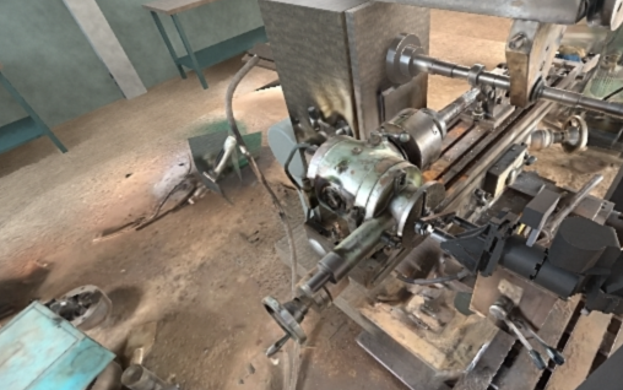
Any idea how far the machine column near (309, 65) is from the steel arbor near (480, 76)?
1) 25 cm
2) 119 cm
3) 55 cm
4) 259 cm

3

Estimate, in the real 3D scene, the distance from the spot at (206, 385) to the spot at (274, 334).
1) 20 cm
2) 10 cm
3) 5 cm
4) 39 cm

4

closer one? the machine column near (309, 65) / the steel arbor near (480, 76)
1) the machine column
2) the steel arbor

2

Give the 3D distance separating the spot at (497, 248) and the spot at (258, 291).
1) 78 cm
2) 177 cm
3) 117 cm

2

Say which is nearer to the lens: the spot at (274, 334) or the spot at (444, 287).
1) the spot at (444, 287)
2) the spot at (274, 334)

1

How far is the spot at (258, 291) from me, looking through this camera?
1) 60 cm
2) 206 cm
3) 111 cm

2

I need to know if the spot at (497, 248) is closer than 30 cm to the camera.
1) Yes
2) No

2

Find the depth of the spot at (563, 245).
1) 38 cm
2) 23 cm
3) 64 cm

1

